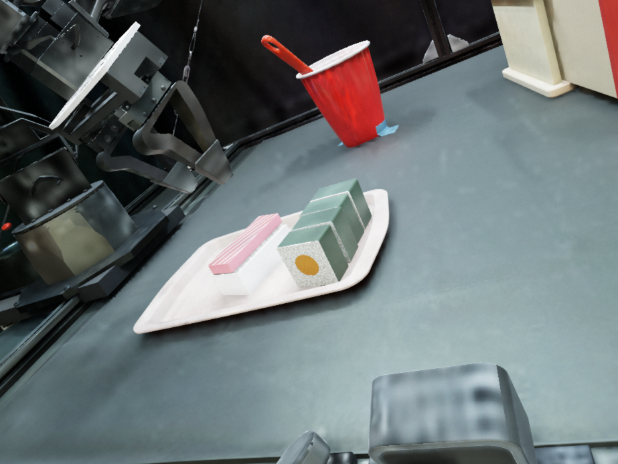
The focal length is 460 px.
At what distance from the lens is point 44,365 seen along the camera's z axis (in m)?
0.438

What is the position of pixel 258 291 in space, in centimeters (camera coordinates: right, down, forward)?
(-4.1, 4.8, 37.1)

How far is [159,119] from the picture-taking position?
3.251 feet

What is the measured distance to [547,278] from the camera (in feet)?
0.805

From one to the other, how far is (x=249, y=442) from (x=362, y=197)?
21.5cm

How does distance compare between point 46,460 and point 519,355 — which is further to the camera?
point 46,460

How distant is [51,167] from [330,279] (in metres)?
0.418

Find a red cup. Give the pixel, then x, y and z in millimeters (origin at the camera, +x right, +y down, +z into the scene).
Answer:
[356, 117], at (60, -146, 583)

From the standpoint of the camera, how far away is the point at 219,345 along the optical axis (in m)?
0.331

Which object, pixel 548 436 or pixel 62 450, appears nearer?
pixel 548 436

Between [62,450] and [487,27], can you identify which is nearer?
[62,450]

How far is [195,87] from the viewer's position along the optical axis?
0.933 meters

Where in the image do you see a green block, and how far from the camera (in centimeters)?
(342, 200), 35.7 centimeters

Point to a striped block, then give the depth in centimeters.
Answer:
[268,226], 39.9 centimeters

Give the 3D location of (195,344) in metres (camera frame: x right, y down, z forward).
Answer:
(-0.085, 0.085, 0.348)

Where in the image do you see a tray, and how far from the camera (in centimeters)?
[195, 292], 42.5 centimeters

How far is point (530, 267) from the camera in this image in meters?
0.259

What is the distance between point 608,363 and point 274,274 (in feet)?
0.803

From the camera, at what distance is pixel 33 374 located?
43.4 centimetres

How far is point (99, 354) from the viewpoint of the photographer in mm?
407

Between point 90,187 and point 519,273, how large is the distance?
1.709 ft
